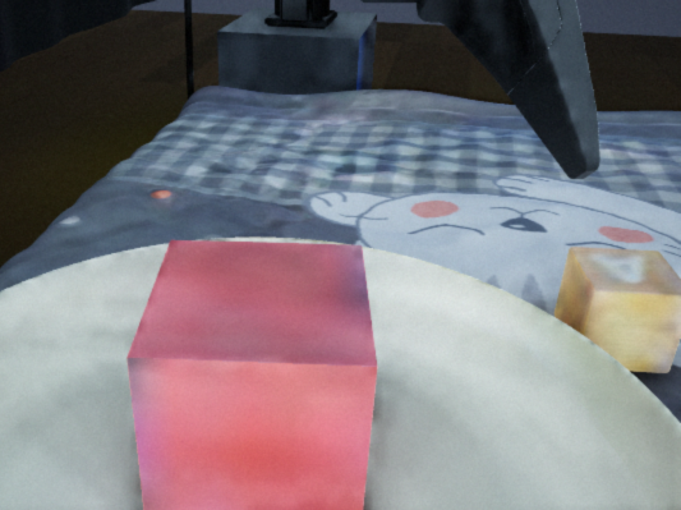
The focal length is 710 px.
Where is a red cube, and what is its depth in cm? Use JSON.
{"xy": [263, 367], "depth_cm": 13.9}
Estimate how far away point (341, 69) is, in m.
0.683
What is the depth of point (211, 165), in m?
0.365
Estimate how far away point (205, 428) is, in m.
0.148
